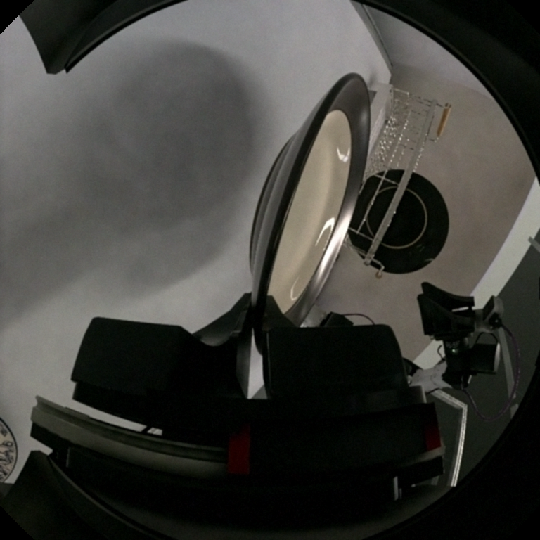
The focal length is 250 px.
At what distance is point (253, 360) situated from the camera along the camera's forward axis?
71.6cm

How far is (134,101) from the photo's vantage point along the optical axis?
12.2cm

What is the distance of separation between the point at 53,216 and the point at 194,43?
161 mm

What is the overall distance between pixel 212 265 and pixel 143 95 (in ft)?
0.714

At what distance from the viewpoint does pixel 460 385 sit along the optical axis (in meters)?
0.386

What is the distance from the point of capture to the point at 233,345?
0.257ft

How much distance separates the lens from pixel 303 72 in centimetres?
24.0

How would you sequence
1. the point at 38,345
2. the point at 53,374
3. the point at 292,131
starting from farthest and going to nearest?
the point at 292,131 → the point at 53,374 → the point at 38,345

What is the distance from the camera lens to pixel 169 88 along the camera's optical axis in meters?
0.136

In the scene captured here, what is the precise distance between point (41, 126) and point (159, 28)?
0.100m

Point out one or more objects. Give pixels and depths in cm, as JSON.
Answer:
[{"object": "plate", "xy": [307, 171], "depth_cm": 16.7}, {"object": "wire dish rack", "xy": [390, 214], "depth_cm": 42.5}]

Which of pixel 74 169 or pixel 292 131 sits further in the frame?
pixel 292 131

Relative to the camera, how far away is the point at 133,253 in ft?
0.634

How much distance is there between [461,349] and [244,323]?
0.489 metres

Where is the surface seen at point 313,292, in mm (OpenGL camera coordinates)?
(49, -25, -271)

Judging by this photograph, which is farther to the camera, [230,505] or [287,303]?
[287,303]

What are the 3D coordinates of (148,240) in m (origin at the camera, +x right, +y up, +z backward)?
(-0.109, 0.027, -0.201)

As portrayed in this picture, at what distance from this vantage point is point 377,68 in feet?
1.357
